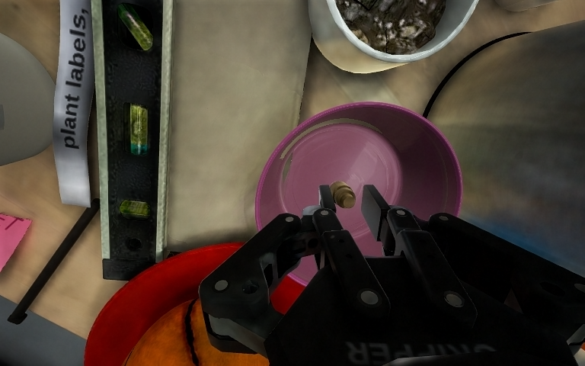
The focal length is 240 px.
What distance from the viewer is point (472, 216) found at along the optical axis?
0.536ft

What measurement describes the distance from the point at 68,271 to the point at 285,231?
0.20 metres

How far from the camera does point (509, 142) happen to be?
122 millimetres

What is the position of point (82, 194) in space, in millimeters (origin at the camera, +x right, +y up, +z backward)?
(-144, -8, -165)

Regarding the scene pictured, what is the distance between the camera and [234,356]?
0.14 m

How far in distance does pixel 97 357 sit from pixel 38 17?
0.799ft

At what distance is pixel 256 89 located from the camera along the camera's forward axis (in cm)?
15.5

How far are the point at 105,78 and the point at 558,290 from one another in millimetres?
229

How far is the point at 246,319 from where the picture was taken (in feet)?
0.25

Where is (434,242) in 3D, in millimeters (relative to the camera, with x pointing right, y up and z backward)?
(55, -23, -93)

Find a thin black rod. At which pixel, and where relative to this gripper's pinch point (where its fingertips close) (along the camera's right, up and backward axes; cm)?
(27, 300), offset (-24.2, -8.0, -1.5)

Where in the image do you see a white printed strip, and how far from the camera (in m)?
[73,132], 0.150 m

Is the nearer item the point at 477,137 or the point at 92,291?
the point at 477,137

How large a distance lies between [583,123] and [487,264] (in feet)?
0.23

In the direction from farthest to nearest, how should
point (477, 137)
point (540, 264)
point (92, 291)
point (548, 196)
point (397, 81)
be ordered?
point (92, 291) → point (397, 81) → point (477, 137) → point (548, 196) → point (540, 264)

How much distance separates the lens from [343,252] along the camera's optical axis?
0.09m

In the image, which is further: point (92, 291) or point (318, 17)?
point (92, 291)

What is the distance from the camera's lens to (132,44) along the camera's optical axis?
14.7 cm

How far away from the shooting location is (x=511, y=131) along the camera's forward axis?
122mm

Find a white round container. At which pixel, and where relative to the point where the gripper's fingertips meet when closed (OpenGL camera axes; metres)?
[356,52], offset (-0.005, 0.076, 0.048)
